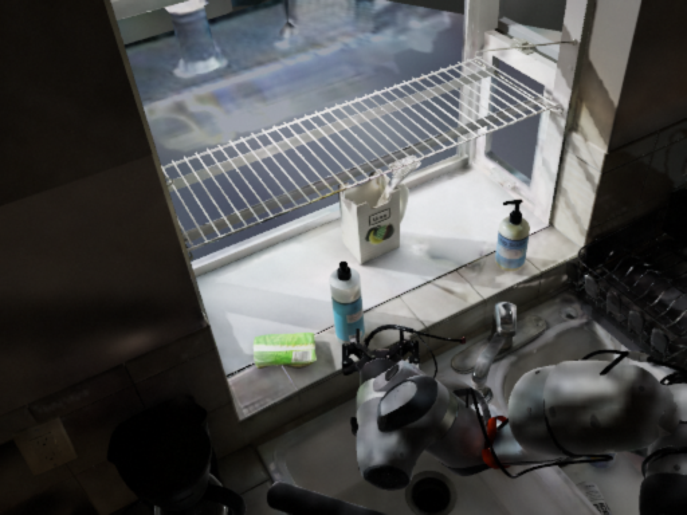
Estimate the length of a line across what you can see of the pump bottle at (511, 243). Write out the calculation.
Physical size ≈ 6.5 cm
Edge pixels: (496, 242), (527, 245)
Size in pixels = √((527 - 496)² + (245 - 242)²) = 31 px
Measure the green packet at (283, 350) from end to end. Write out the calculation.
Physical size ≈ 12.9 cm
Edge pixels: (253, 350), (315, 350)
Size in pixels = 315 - 253 = 62 px
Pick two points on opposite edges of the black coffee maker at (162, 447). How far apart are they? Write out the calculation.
Physical size ≈ 17.7 cm
Edge pixels: (143, 410), (193, 504)
Size in pixels = √((193 - 143)² + (504 - 410)²) = 106 px
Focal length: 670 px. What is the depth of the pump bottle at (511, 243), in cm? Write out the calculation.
Depth = focal length × physical size / size in pixels = 670 × 6.5 / 31 = 140.5 cm
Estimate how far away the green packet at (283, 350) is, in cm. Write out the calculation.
Depth = focal length × physical size / size in pixels = 670 × 12.9 / 62 = 139.4 cm
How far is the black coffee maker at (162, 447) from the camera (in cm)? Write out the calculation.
Depth = focal length × physical size / size in pixels = 670 × 17.7 / 106 = 111.9 cm
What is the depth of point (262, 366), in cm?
136.8
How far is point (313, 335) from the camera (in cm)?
141.2
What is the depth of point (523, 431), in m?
0.813
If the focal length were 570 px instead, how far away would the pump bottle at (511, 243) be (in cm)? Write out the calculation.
Depth = focal length × physical size / size in pixels = 570 × 6.5 / 31 = 119.5 cm
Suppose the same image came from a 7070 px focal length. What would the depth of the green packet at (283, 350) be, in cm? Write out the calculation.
Depth = focal length × physical size / size in pixels = 7070 × 12.9 / 62 = 1471.0 cm
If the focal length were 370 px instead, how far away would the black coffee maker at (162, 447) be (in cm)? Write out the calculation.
Depth = focal length × physical size / size in pixels = 370 × 17.7 / 106 = 61.8 cm
